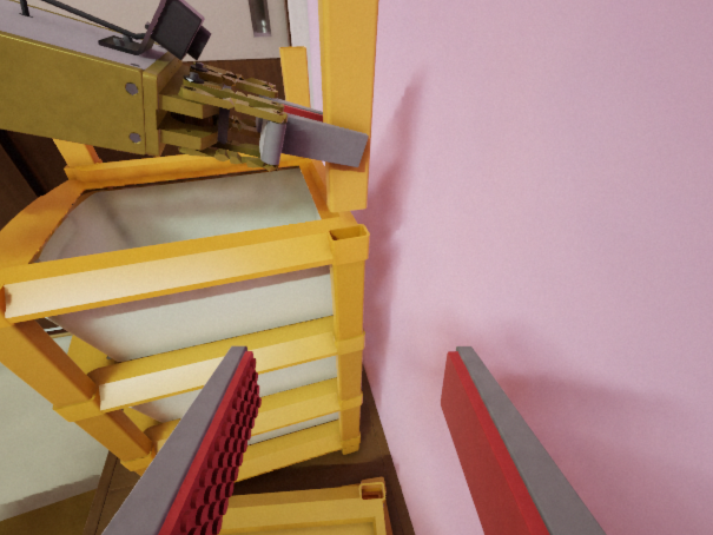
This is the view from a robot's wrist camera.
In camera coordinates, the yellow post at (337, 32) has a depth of 19 centimeters.
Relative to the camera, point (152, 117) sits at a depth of 16 centimeters.
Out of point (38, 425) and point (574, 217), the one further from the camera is point (38, 425).
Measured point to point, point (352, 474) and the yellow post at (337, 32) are 65 centimeters apart.
